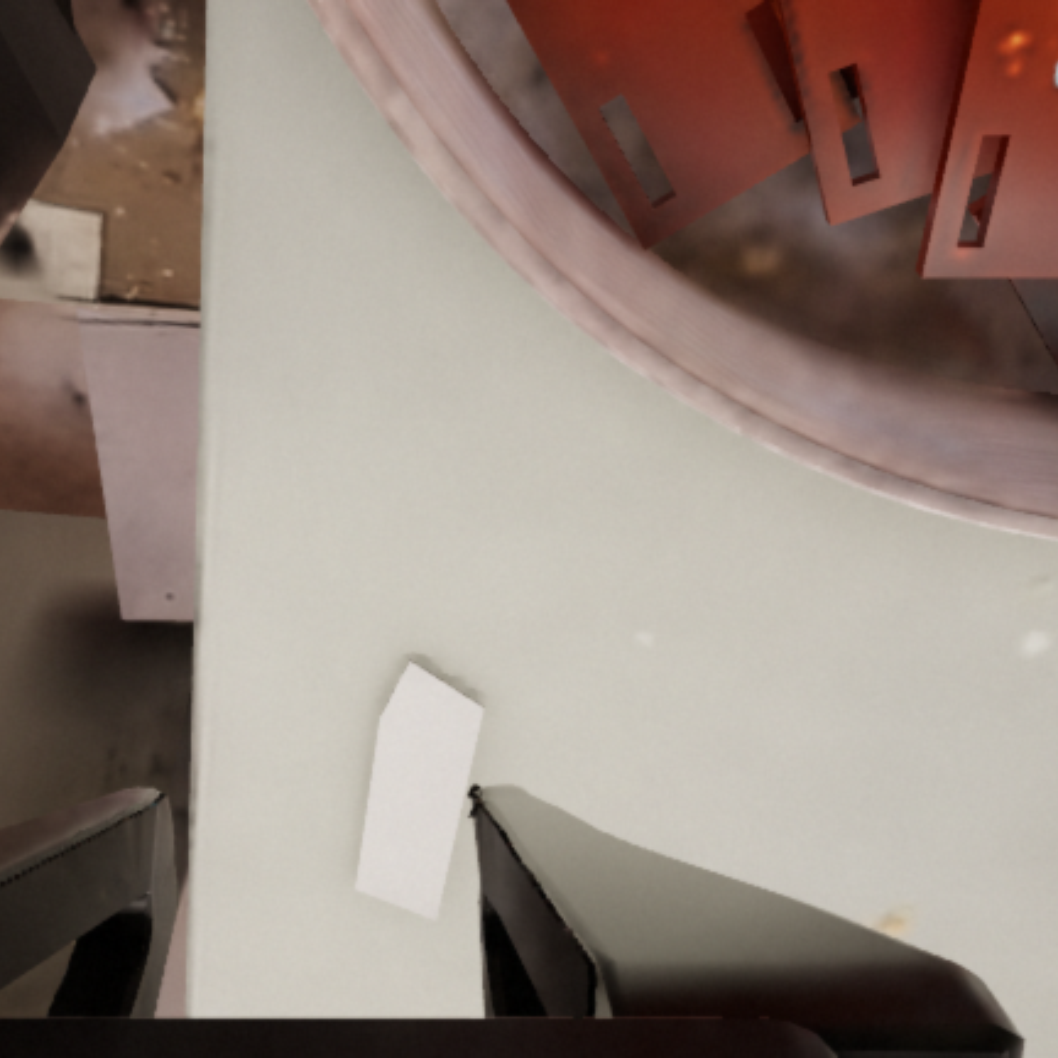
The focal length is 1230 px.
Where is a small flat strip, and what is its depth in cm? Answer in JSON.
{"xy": [439, 718], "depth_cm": 19.9}
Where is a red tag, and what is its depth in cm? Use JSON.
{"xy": [890, 84], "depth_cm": 13.4}
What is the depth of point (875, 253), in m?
0.151
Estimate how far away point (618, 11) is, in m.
0.134
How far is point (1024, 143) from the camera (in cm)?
13.4
